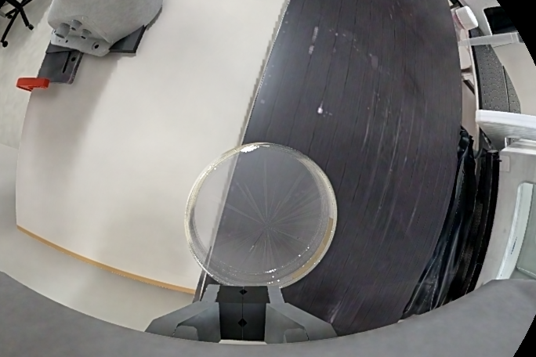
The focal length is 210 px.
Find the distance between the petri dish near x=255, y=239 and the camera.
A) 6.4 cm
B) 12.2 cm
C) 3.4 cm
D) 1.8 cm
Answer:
B
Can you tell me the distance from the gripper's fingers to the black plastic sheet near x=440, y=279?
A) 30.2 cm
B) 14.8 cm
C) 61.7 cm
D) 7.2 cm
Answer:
A
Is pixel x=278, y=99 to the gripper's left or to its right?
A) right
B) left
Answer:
A
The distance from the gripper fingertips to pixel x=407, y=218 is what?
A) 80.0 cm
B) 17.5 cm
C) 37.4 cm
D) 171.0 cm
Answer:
B
